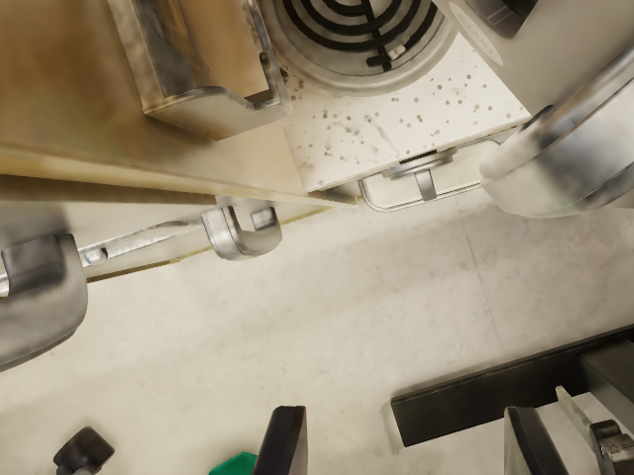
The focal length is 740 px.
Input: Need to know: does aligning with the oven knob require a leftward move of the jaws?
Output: Nope.
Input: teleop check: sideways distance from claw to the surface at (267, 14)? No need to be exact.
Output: Left 0.08 metres.
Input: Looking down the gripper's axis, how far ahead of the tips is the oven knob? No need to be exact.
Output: 0.37 metres.
